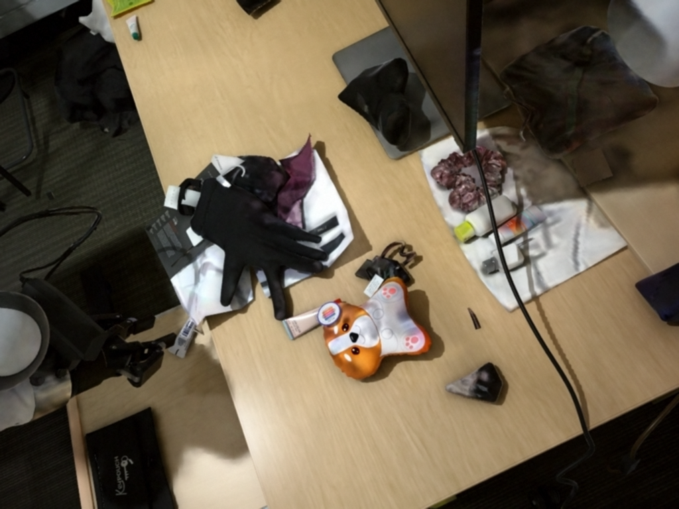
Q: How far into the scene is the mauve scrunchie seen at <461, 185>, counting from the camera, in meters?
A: Approximately 0.818 m.
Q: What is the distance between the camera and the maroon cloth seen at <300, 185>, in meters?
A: About 0.868 m.
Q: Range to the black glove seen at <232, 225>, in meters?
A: Approximately 0.836 m.
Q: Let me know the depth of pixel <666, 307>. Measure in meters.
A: 0.675 m, roughly.
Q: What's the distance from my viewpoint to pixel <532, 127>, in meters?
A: Roughly 0.832 m from the viewpoint.
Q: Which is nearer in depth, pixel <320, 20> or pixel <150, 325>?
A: It's pixel <150, 325>.
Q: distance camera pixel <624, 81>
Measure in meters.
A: 0.826 m, roughly.
